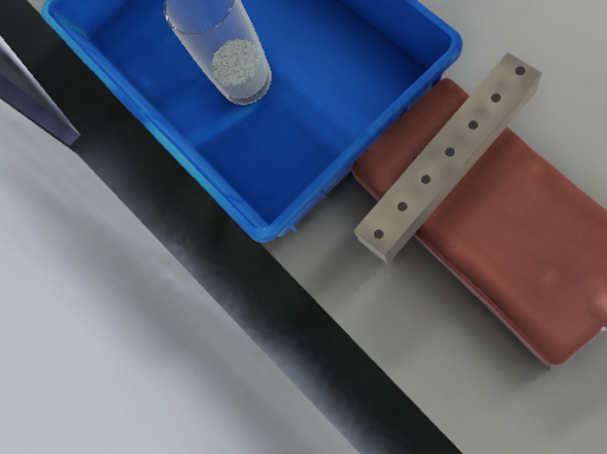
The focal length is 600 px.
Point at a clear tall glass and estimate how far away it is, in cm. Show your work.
Location: (219, 49)
Edge pixels: (191, 54), (251, 24)
Size in the image = sqrt((251 - 191)**2 + (54 - 24)**2) = 67 px
True size ~ 5.9 cm
Distance = focal length * true size / size in the image = 600 * 5.9 / 67 = 52.8 cm
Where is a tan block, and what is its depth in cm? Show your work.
Location: (460, 151)
Edge pixels: (369, 249), (528, 65)
Size in the image = sqrt((528 - 369)**2 + (249 - 65)**2) = 243 px
True size ~ 19.0 cm
Distance = focal length * true size / size in the image = 600 * 19.0 / 243 = 46.9 cm
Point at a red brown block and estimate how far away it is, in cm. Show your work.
Location: (500, 255)
Edge pixels: (491, 311), (590, 196)
Size in the image = sqrt((590 - 491)**2 + (311 - 196)**2) = 152 px
True size ~ 11.8 cm
Distance = focal length * true size / size in the image = 600 * 11.8 / 152 = 46.6 cm
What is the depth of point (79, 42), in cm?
61.2
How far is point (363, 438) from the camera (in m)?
1.25
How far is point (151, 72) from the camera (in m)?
0.63
